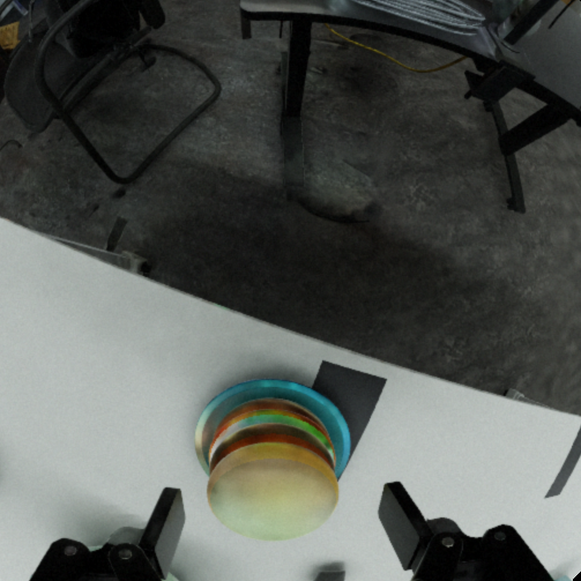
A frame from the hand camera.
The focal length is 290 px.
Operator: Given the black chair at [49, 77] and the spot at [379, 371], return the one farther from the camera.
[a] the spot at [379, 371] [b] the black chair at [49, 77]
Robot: b
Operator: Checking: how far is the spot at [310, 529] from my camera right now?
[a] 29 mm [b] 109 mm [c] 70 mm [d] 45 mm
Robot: b
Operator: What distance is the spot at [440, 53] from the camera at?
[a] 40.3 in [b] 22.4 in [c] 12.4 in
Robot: a
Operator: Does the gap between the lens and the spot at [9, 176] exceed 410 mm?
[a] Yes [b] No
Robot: a
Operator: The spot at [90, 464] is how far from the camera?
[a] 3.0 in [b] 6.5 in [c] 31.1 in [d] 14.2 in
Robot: b
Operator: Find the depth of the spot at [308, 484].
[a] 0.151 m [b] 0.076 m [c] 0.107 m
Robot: c
